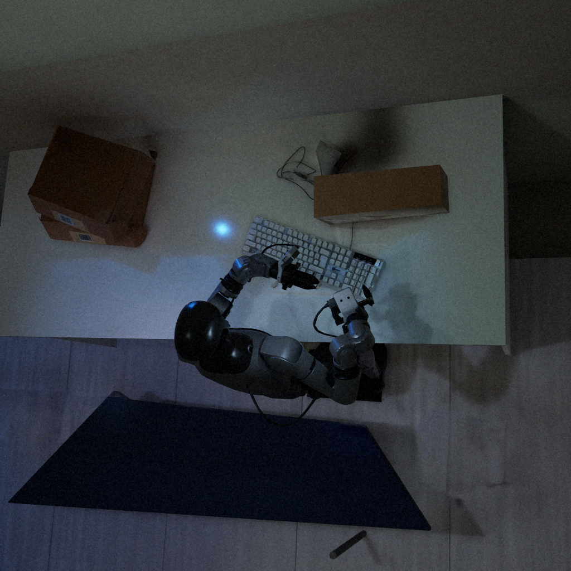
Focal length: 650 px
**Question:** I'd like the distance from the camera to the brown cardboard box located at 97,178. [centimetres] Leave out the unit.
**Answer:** 211

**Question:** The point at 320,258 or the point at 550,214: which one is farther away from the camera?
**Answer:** point at 550,214

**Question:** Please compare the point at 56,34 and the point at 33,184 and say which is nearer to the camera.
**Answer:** point at 56,34

